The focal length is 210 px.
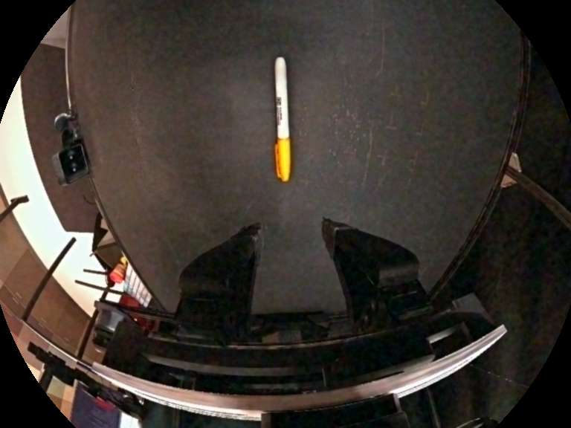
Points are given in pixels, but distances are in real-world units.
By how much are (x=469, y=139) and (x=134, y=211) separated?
1.762 feet

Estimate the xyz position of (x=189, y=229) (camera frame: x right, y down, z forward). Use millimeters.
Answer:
(-143, 23, 283)

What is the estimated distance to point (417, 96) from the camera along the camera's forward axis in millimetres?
190

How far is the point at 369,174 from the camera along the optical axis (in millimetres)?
253

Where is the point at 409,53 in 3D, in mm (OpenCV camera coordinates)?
(146, -189, 159)

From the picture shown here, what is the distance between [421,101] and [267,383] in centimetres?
30.6

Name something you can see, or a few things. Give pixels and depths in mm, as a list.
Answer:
- white pen (279, 99): 185 mm
- orange cylinder (282, 160): 222 mm

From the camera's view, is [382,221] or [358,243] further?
[382,221]

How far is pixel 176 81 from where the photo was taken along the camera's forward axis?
6.66 inches

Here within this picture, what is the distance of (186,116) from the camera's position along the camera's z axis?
194 millimetres

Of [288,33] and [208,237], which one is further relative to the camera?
[208,237]

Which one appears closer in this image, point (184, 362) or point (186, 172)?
point (184, 362)

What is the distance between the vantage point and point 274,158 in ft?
0.766

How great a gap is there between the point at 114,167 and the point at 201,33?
0.208m

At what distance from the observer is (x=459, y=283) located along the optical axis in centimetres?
38.4

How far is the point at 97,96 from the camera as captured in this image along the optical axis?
15.4cm

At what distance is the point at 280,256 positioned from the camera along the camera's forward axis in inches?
12.86

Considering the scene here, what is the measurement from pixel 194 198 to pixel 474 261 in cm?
59.9
